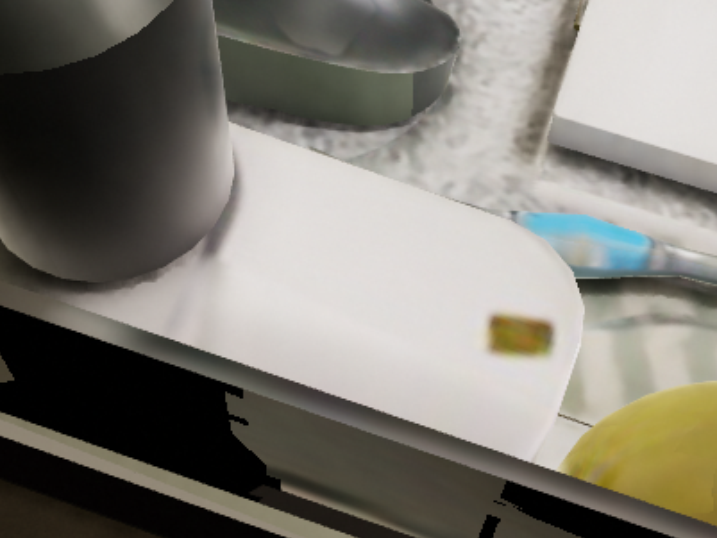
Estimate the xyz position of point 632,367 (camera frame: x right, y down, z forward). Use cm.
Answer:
(5.8, 2.1, 24.0)

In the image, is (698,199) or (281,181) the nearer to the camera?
(281,181)

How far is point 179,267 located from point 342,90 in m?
0.088

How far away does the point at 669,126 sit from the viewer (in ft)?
0.836

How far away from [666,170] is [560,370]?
0.323ft

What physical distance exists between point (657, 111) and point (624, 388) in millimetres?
66

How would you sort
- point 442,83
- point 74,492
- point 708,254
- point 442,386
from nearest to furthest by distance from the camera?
point 442,386, point 708,254, point 442,83, point 74,492

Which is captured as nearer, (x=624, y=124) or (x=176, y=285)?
(x=176, y=285)

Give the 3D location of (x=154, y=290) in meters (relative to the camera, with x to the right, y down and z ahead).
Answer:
(-0.032, 0.003, 0.182)

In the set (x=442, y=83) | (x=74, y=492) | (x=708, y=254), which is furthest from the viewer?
(x=74, y=492)

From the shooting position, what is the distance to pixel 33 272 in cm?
18.4

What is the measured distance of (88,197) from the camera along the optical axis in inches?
6.16

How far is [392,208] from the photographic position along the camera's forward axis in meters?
0.189

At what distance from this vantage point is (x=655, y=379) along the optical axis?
0.239 metres

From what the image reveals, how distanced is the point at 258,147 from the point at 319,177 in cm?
1.2

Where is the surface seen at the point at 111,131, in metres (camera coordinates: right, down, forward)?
(-0.031, -0.017, 0.145)

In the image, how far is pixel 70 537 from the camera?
0.967 m

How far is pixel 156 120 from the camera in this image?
149 millimetres

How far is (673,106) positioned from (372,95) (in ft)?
0.227

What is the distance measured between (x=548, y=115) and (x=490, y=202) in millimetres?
30

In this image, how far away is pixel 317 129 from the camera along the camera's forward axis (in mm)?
268

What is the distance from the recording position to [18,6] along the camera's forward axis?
0.420 feet

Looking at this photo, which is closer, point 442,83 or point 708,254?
point 708,254
